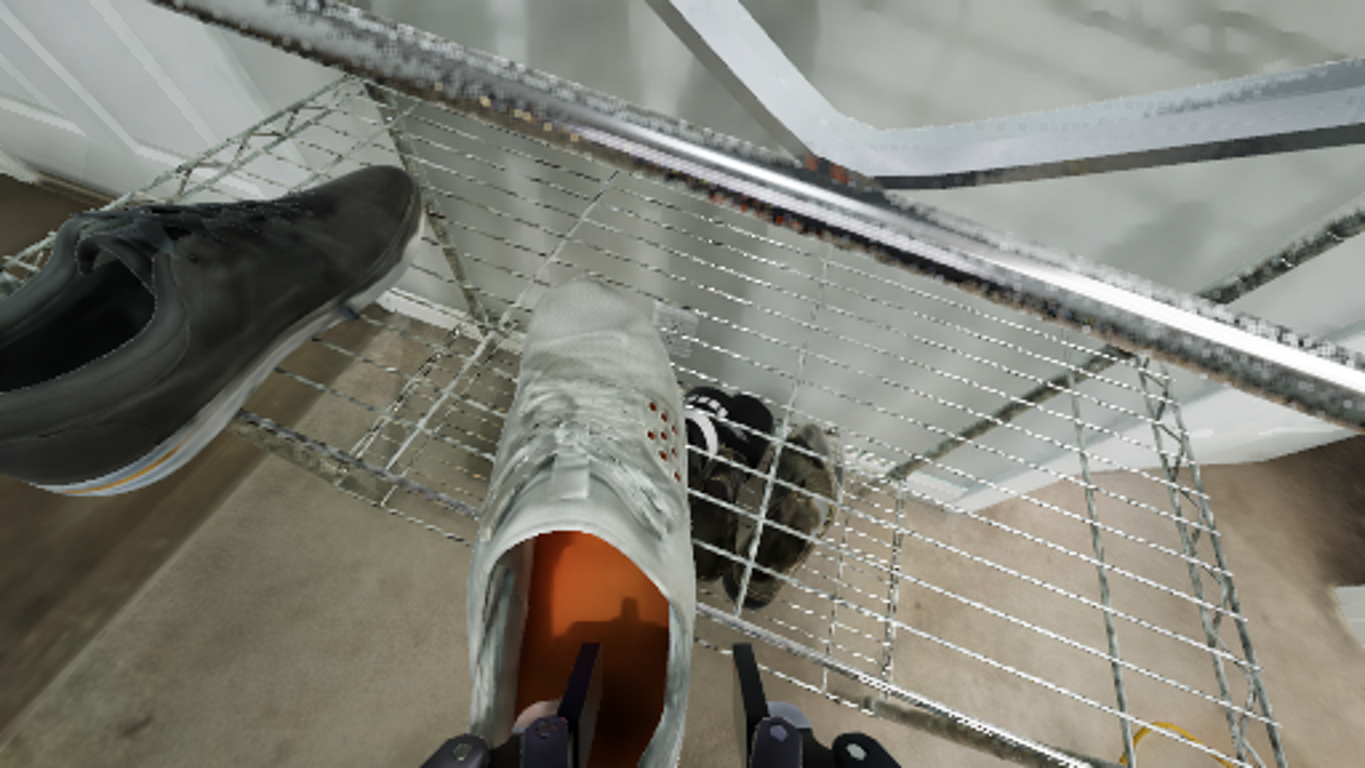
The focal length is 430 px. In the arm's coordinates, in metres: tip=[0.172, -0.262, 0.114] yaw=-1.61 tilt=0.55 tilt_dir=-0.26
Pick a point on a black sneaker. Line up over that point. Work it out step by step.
Black sneaker: at (147, 366)
Where the gripper would land: (656, 658)
Offset right in the image ≈ -0.262 m
Offset up in the image ≈ 0.126 m
Image right, in the arm's axes = (cos(yaw), sin(yaw)) = (cos(-1.61), sin(-1.61)) = (-0.039, -0.999)
Image up, in the arm's axes = (-sin(yaw), cos(yaw)) = (0.999, -0.039)
Move = offset right × image right + offset up × image up = -0.262 × (-0.039, -0.999) + 0.126 × (0.999, -0.039) = (0.136, 0.257) m
Target = tip + move = (0.172, -0.262) + (0.136, 0.257) = (0.308, -0.005) m
Length of the move = √(0.136² + 0.257²) = 0.291 m
Lined up before moving (within 0.02 m)? 0.291 ≥ 0.02, so no
